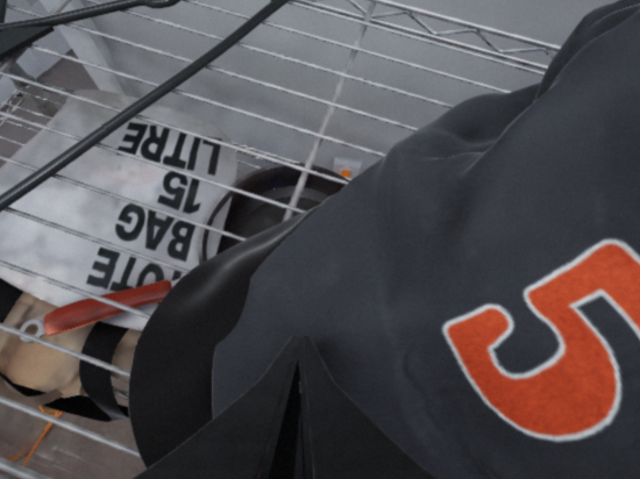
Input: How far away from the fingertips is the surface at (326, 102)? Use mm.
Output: Right now, the surface at (326, 102) is 201 mm from the gripper tips.
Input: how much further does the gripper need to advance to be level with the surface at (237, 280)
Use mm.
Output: In the gripper's forward direction, the gap from the tips to the surface at (237, 280) measures 45 mm.
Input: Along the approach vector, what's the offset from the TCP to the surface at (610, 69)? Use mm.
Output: Along the gripper's pointing direction, the surface at (610, 69) lies ahead of the fingertips by 14 mm.
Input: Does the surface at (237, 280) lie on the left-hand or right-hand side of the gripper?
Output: The surface at (237, 280) lies to the gripper's left.
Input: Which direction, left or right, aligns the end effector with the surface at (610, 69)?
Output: Aligning the TCP with the surface at (610, 69) requires a shift to the right.
